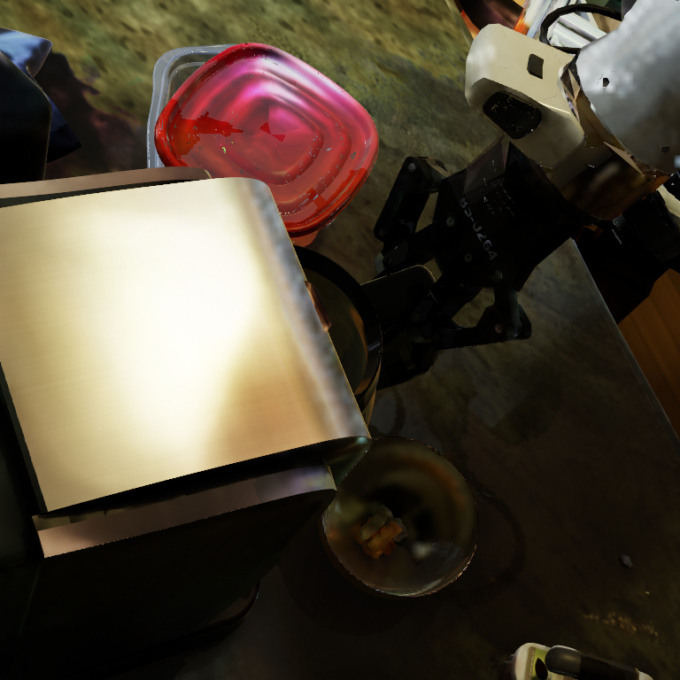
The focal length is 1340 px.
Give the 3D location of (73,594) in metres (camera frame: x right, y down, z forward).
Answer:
(-0.132, 0.126, 0.665)

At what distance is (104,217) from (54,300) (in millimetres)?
54

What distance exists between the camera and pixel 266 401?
2.125 ft

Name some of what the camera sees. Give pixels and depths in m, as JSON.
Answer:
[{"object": "gummy sweets", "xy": [387, 536], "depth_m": 0.998}]

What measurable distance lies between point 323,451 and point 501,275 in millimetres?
199

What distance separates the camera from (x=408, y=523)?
3.359 ft

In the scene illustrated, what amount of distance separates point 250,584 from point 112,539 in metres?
0.237

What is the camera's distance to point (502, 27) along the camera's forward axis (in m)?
0.763

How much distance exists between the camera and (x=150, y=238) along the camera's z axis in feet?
2.178

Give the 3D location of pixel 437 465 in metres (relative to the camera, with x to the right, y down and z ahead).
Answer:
(0.073, 0.094, 1.006)

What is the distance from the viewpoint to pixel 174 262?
0.663 meters

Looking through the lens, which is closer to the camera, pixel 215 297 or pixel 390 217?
pixel 215 297

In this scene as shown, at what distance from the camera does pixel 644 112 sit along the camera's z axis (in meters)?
0.711

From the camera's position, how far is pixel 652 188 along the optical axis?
2.490ft

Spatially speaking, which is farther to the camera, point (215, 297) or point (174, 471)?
point (215, 297)

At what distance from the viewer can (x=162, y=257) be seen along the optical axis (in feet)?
2.170

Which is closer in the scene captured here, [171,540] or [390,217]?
[171,540]

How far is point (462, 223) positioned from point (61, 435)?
319 millimetres
